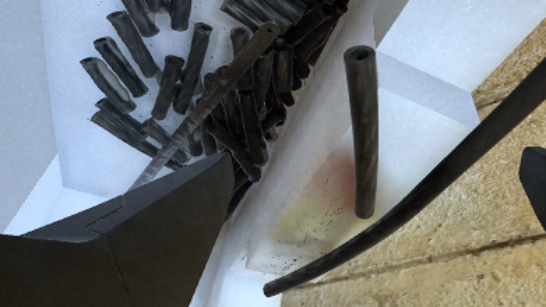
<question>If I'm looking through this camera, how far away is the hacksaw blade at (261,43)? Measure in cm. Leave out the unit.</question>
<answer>24.7</answer>
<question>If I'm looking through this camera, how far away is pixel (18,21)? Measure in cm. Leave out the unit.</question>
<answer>25.4</answer>
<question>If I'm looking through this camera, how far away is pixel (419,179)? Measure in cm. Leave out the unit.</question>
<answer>18.6</answer>
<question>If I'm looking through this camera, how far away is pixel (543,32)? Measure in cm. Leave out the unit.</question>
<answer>48.3</answer>
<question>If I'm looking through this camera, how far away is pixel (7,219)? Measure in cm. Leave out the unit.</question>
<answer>34.4</answer>
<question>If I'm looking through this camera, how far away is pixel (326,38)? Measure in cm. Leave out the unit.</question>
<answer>25.7</answer>
